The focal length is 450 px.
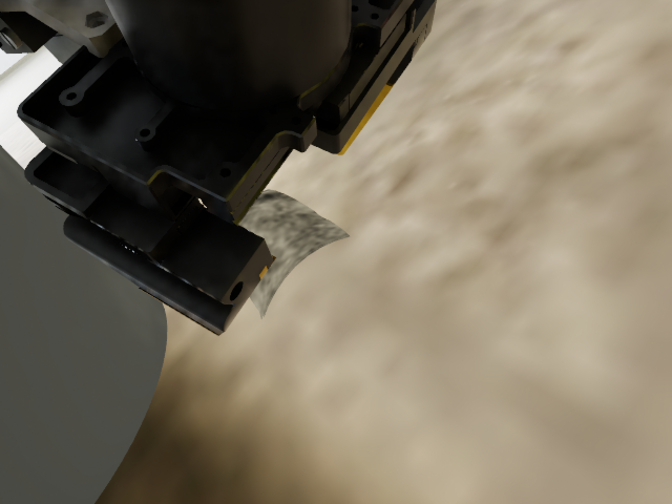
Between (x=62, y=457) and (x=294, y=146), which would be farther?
(x=62, y=457)

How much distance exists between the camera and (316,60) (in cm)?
10.4

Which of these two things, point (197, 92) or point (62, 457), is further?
point (62, 457)

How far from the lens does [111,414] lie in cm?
17.9

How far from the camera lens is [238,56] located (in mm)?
93

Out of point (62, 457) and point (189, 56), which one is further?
point (62, 457)

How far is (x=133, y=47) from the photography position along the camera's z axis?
102mm

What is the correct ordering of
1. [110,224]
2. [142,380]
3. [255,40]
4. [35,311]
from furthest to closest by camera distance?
1. [142,380]
2. [35,311]
3. [110,224]
4. [255,40]

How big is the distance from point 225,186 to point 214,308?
0.040m

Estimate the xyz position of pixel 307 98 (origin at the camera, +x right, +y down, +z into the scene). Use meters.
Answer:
(-0.007, -0.038, 0.111)

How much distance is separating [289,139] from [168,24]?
34mm

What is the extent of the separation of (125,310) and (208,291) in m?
0.107

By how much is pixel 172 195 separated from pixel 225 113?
2.4cm

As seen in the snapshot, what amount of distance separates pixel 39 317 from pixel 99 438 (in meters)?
0.052

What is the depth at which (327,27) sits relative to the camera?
10.0cm

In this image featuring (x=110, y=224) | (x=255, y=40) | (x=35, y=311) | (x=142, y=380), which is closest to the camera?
(x=255, y=40)

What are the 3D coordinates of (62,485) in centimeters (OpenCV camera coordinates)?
(-9.9, 8.5, 16.4)

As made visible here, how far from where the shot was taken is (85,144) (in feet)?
0.355

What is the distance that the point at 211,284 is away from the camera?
115 mm

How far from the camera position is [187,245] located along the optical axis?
120 mm

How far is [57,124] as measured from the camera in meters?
0.111

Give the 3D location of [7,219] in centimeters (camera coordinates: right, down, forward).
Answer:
(-11.6, -1.1, 16.0)
